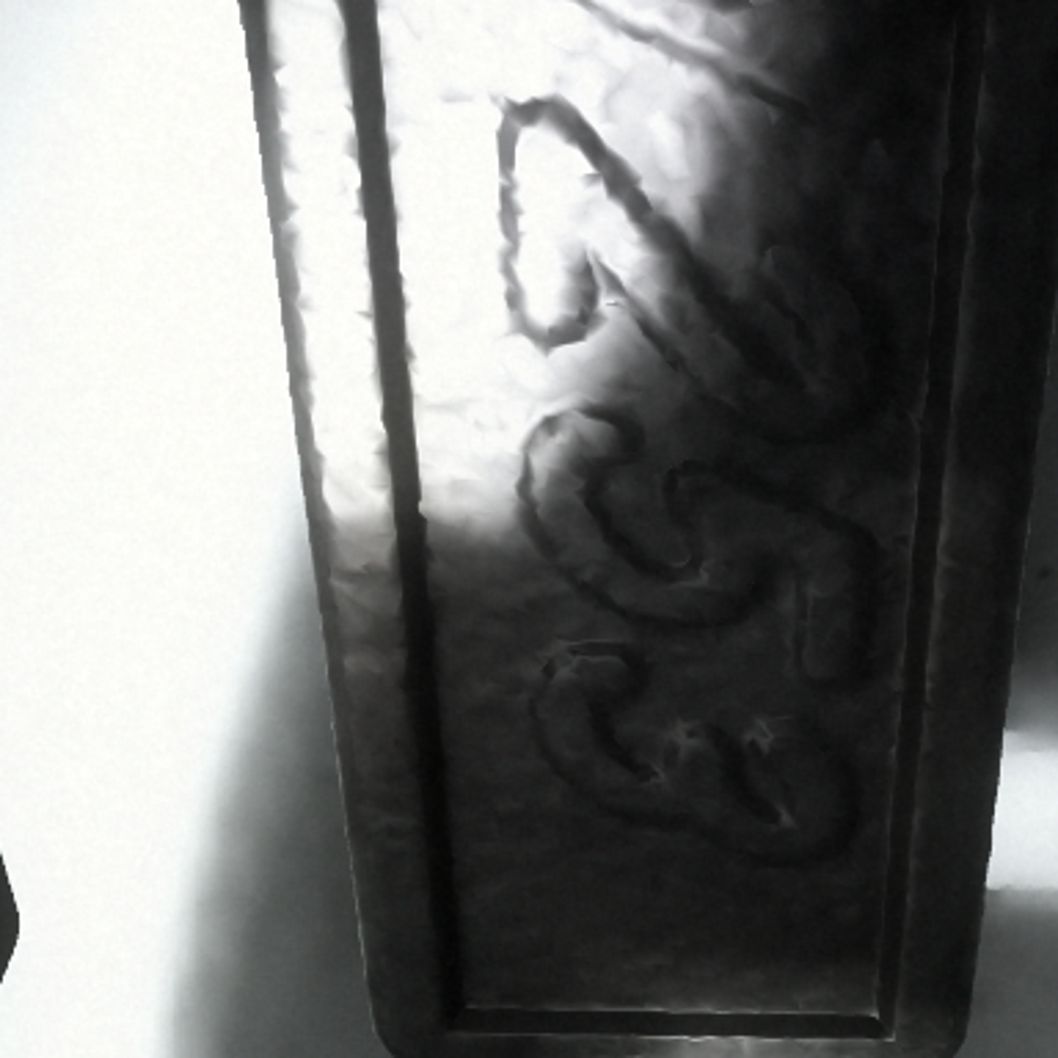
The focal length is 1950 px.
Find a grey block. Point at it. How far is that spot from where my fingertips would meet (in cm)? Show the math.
Where the fingertips would meet: at (657, 848), depth ≈ 11.1 cm
Grey block: at (759, 243), depth ≈ 12.2 cm
Ahead = object depth - fingertip depth = 12.2 - 11.1 = 1.1 cm
Right of the fingertips ≈ 0.6 cm
Down from the fingertips ≈ -3.6 cm
Straight-line distance = √(ahead² + right² + down²) = √(1.1² + 0.6² + (-3.6)²) = 3.8 cm
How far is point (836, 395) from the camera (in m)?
0.128
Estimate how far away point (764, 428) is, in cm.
12.9
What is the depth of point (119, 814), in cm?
18.7
